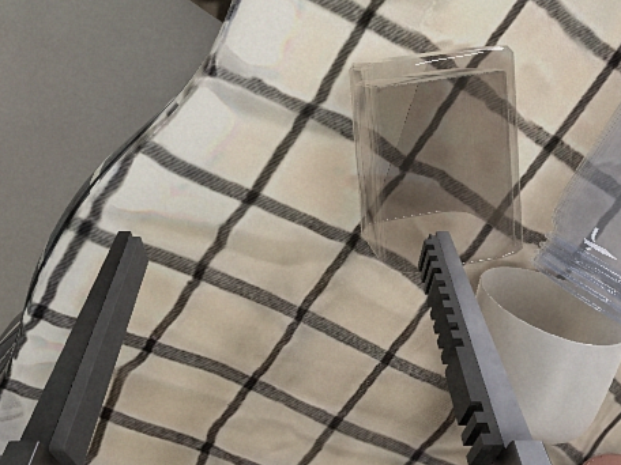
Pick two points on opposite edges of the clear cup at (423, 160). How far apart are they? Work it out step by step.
Physical size: about 6.8 cm
Edge pixels: (355, 166), (518, 153)
Size in pixels = sqrt((518 - 355)^2 + (166 - 153)^2) = 164 px
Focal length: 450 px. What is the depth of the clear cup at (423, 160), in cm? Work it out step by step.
Depth = focal length * physical size / size in pixels = 450 * 6.8 / 164 = 18.7 cm
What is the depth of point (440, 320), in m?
0.113
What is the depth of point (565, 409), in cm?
20.5
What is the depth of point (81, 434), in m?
0.093
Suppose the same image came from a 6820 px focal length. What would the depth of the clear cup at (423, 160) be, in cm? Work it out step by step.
Depth = focal length * physical size / size in pixels = 6820 * 6.8 / 164 = 282.8 cm
